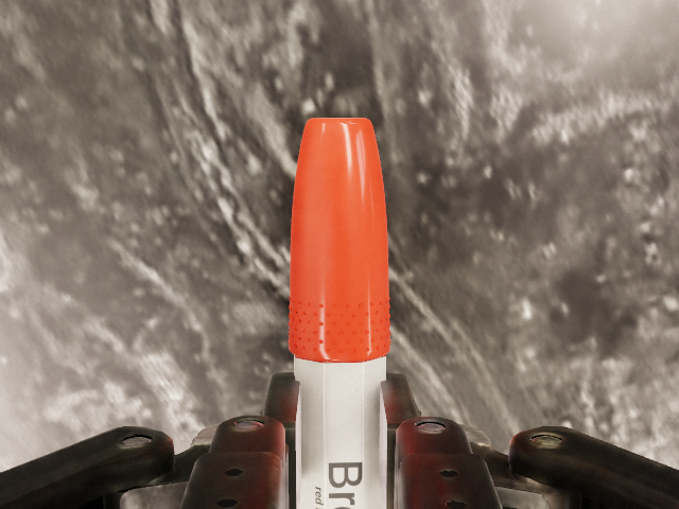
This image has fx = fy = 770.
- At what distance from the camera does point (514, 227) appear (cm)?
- It's roughly 20.4 cm from the lens.
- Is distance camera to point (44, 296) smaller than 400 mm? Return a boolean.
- True
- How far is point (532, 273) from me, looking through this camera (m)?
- Depth: 0.206 m.
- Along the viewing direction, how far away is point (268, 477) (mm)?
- I'd say 98 mm.
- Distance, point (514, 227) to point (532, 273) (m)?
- Close to 0.013 m.
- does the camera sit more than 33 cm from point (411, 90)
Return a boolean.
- False
